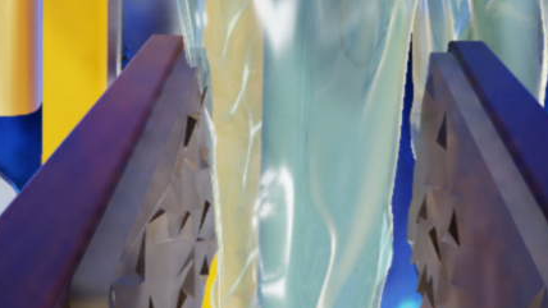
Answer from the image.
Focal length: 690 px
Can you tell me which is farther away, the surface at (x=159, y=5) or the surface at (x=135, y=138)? The surface at (x=159, y=5)
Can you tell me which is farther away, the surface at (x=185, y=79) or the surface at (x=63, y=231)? The surface at (x=185, y=79)
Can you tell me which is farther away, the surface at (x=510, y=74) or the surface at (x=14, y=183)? The surface at (x=14, y=183)
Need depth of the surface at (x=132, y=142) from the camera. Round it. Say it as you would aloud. Two inches
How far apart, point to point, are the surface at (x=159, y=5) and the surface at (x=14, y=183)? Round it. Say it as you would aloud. Two inches
